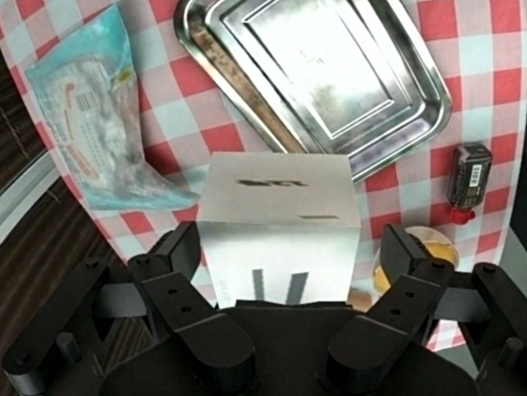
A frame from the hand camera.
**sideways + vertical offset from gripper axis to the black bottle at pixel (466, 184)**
right 0.199 metres, down 0.023 metres

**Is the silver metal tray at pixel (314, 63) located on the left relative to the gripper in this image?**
no

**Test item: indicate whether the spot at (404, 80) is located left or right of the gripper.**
right

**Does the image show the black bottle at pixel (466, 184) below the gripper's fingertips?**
no

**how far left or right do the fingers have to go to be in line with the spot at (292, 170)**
right 0.001 metres

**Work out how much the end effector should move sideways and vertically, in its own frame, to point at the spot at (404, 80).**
right 0.112 metres, up 0.084 metres

